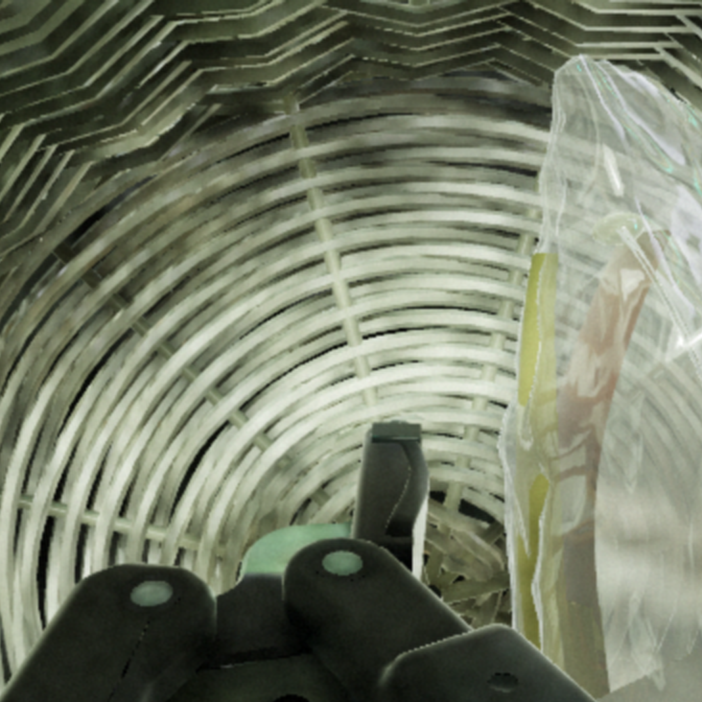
How far from the camera would you say the point at <490, 202> is? No need to be exact. Say it as you would aloud.
Nineteen centimetres
Distance of the point at <41, 472> from the gripper fingertips? No need to be exact. Say it as you would aloud.
Ten centimetres
Gripper needs to go left or right to reach the point at <490, 202>?
Left
Would you say the end effector should go up or down, in its camera view, to point directly at the point at <490, 202>?
Up
